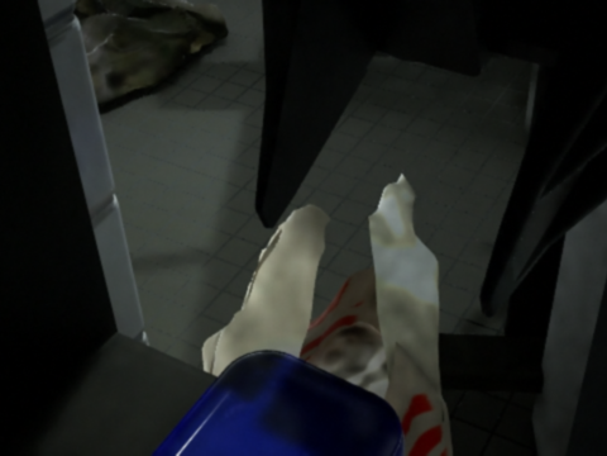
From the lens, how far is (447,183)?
1420mm

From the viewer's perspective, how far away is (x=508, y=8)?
11.68 inches

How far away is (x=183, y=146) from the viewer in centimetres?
152.8

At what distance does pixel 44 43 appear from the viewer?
0.261 m

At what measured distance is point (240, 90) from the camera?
165.5 cm

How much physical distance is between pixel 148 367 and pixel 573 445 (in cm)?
65.1

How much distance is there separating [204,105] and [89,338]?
1327 mm

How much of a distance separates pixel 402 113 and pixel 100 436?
52.20 inches

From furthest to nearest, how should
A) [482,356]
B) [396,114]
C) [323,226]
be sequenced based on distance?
[396,114]
[482,356]
[323,226]

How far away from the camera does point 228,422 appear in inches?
11.00

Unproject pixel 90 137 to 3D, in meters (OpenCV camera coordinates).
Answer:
(-0.076, -0.032, 0.328)

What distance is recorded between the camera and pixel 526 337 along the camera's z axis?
1.038 metres

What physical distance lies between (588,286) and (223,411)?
1.895 feet

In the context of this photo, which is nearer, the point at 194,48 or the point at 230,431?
the point at 230,431

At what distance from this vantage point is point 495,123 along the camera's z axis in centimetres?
154.1

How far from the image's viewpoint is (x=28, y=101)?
10.32 inches

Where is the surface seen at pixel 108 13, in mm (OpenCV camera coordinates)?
(-362, -398, 1718)

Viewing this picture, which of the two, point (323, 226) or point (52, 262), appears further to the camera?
point (323, 226)

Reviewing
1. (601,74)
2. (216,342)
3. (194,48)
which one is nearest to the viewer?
(601,74)

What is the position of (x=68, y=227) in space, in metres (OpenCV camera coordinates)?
(-0.074, 0.000, 0.294)

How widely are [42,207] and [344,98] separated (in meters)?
0.104

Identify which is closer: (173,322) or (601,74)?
(601,74)

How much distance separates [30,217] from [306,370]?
0.318 feet
